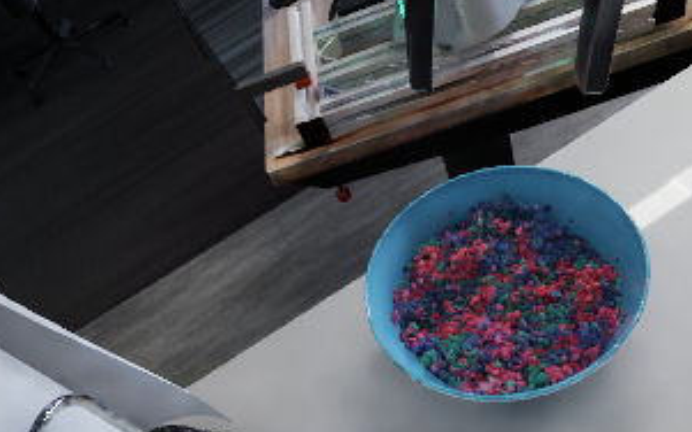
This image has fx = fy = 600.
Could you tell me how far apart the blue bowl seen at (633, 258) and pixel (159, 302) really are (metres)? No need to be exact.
About 1.7 m, straight-line.
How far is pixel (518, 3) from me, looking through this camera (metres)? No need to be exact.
0.8 m.
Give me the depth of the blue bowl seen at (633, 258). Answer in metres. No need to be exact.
I'd say 0.4 m.
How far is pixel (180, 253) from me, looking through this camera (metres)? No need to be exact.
Estimated at 1.9 m.
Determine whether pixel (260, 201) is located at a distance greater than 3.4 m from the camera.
no
